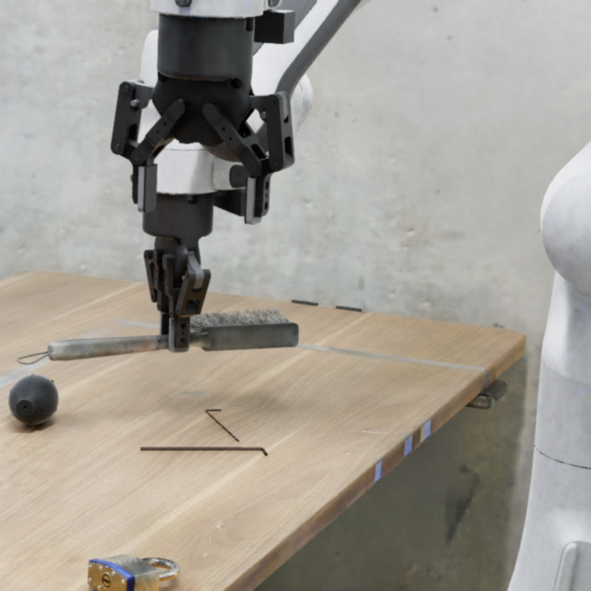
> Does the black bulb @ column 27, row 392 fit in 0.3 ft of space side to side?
yes
